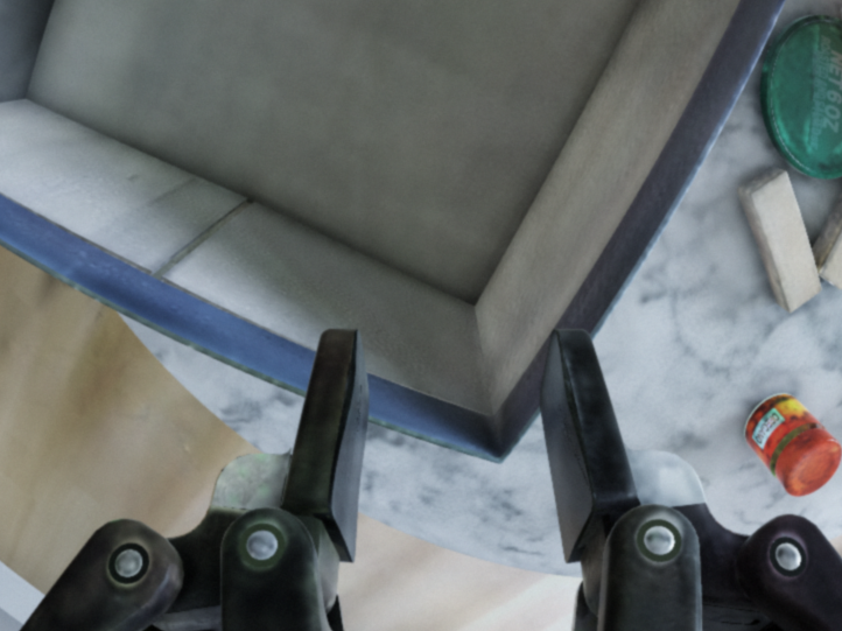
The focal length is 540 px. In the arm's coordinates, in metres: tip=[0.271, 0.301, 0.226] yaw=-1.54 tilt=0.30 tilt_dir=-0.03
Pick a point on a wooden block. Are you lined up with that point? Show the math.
Wooden block: pixel (834, 259)
Where the gripper would land: (440, 199)
Gap right in the image: about 0.215 m
Gap up in the image: about -0.025 m
Image right, in the arm's axes = (cos(yaw), sin(yaw)) = (cos(-1.54), sin(-1.54)) = (0.031, -1.000)
Image up, in the arm's axes = (-sin(yaw), cos(yaw)) = (1.000, 0.031)
Move = gap right * image right + gap up * image up = 0.215 * (0.031, -1.000) + (-0.025) * (1.000, 0.031) = (-0.018, -0.216) m
Goal = tip + move = (0.271, 0.301) + (-0.018, -0.216) = (0.253, 0.085) m
Length of the move = sqrt((-0.018)^2 + (-0.216)^2) = 0.217 m
Lined up (within 0.02 m)? 0.217 >= 0.02, so no
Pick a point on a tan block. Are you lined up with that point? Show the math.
Tan block: pixel (781, 264)
Where the gripper would land: (440, 199)
Gap right in the image: about 0.176 m
Gap up in the image: about -0.027 m
Image right, in the arm's axes = (cos(yaw), sin(yaw)) = (cos(-1.54), sin(-1.54)) = (0.031, -1.000)
Image up, in the arm's axes = (-sin(yaw), cos(yaw)) = (1.000, 0.031)
Move = gap right * image right + gap up * image up = 0.176 * (0.031, -1.000) + (-0.027) * (1.000, 0.031) = (-0.022, -0.177) m
Goal = tip + move = (0.271, 0.301) + (-0.022, -0.177) = (0.249, 0.124) m
Length of the move = sqrt((-0.022)^2 + (-0.177)^2) = 0.178 m
Lined up (within 0.02 m)? 0.178 >= 0.02, so no
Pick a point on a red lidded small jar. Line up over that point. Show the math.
Red lidded small jar: pixel (763, 429)
Where the gripper would land: (440, 199)
Gap right in the image: about 0.193 m
Gap up in the image: about -0.132 m
Image right, in the arm's axes = (cos(yaw), sin(yaw)) = (cos(-1.54), sin(-1.54)) = (0.031, -1.000)
Image up, in the arm's axes = (-sin(yaw), cos(yaw)) = (1.000, 0.031)
Move = gap right * image right + gap up * image up = 0.193 * (0.031, -1.000) + (-0.132) * (1.000, 0.031) = (-0.126, -0.197) m
Goal = tip + move = (0.271, 0.301) + (-0.126, -0.197) = (0.145, 0.104) m
Length of the move = sqrt((-0.126)^2 + (-0.197)^2) = 0.234 m
Already lined up (within 0.02 m)? 0.234 >= 0.02, so no
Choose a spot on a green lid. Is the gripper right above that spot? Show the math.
Green lid: pixel (841, 84)
Where the gripper would land: (440, 199)
Gap right in the image: about 0.211 m
Gap up in the image: about 0.070 m
Image right, in the arm's axes = (cos(yaw), sin(yaw)) = (cos(-1.54), sin(-1.54)) = (0.031, -1.000)
Image up, in the arm's axes = (-sin(yaw), cos(yaw)) = (1.000, 0.031)
Move = gap right * image right + gap up * image up = 0.211 * (0.031, -1.000) + 0.070 * (1.000, 0.031) = (0.077, -0.209) m
Goal = tip + move = (0.271, 0.301) + (0.077, -0.209) = (0.348, 0.092) m
Length of the move = sqrt(0.077^2 + (-0.209)^2) = 0.223 m
Lined up (within 0.02 m)? 0.223 >= 0.02, so no
